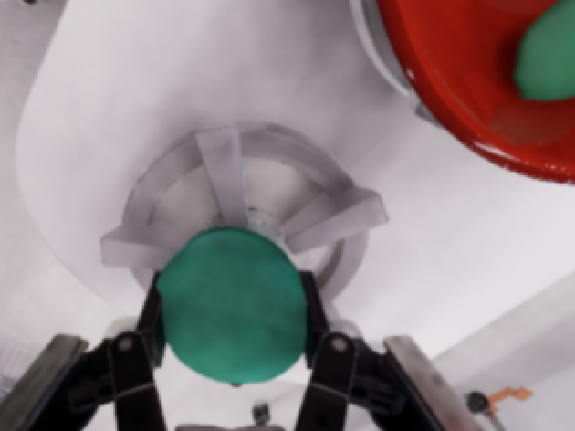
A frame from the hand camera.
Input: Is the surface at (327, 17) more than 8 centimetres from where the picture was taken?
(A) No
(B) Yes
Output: B
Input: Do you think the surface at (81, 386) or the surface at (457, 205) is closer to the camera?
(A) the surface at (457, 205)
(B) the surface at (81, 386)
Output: B
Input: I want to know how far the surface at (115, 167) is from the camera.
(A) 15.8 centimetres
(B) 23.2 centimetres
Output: A
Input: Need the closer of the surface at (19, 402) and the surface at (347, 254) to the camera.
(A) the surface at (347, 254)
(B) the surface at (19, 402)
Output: B
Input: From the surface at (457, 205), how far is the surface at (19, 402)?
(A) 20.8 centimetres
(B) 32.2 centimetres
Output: A
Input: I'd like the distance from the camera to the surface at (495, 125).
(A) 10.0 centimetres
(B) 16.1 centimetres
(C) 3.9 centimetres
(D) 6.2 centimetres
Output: A
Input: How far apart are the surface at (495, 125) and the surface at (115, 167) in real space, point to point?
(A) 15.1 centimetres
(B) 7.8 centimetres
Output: A
